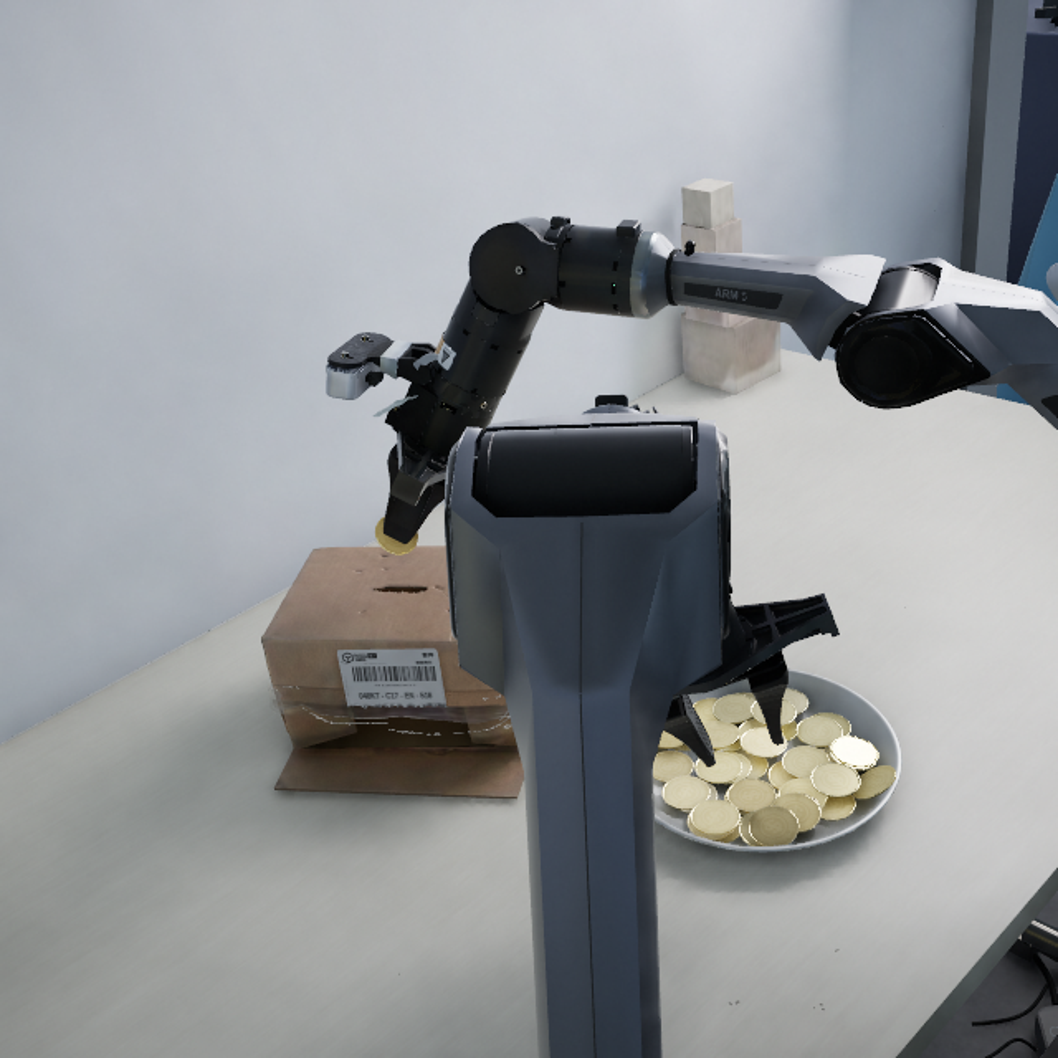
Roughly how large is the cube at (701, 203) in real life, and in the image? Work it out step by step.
True size ≈ 5.6 cm
Endpoints: (683, 203), (733, 203)
Apparent size = 733 − 683 = 50 px
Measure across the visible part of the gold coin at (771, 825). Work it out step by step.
True size ≈ 3.4 cm
Endpoints: (747, 825), (798, 825)
Apparent size = 798 − 747 = 51 px
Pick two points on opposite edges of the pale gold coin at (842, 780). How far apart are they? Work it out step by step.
True size ≈ 3.5 cm
Endpoints: (810, 780), (861, 780)
Apparent size = 861 − 810 = 51 px
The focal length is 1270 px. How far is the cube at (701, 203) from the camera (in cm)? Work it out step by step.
Distance = focal length × true size ÷ apparent size = 1270 × 5.6 ÷ 50 = 142.2 cm
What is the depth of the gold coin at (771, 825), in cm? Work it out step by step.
Distance = focal length × true size ÷ apparent size = 1270 × 3.4 ÷ 51 = 84.7 cm
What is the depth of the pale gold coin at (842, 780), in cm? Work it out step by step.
Distance = focal length × true size ÷ apparent size = 1270 × 3.5 ÷ 51 = 87.2 cm
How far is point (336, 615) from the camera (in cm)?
96.3
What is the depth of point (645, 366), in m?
1.490
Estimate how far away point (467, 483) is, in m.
0.427
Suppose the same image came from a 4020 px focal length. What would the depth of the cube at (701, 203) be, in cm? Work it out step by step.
Distance = focal length × true size ÷ apparent size = 4020 × 5.6 ÷ 50 = 450.2 cm
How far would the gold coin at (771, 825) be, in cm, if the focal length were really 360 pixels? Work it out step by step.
Distance = focal length × true size ÷ apparent size = 360 × 3.4 ÷ 51 = 24.0 cm
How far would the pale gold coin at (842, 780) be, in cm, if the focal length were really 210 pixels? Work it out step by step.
Distance = focal length × true size ÷ apparent size = 210 × 3.5 ÷ 51 = 14.4 cm
